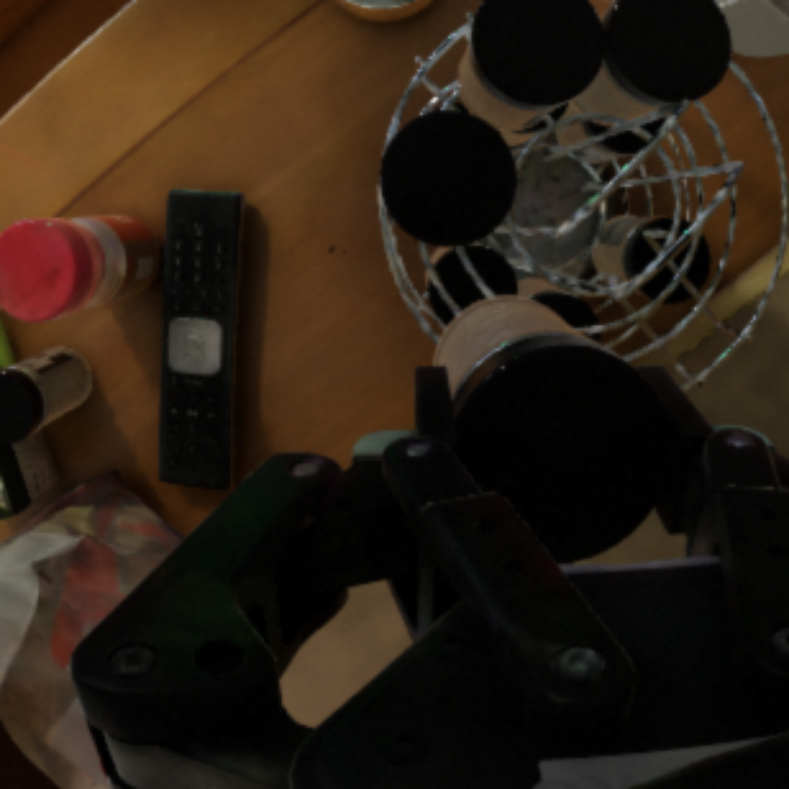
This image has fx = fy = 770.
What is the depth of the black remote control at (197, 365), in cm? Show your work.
Actual size ≈ 18.9 cm
Edges: (192, 486), (206, 192)
Size in pixels = sqrt((206 - 192)^2 + (486 - 192)^2) = 294 px
Distance = focal length * actual size / size in pixels = 770 * 18.9 / 294 = 49.5 cm
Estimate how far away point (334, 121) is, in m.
0.470
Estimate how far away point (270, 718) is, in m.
0.079
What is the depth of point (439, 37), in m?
0.456
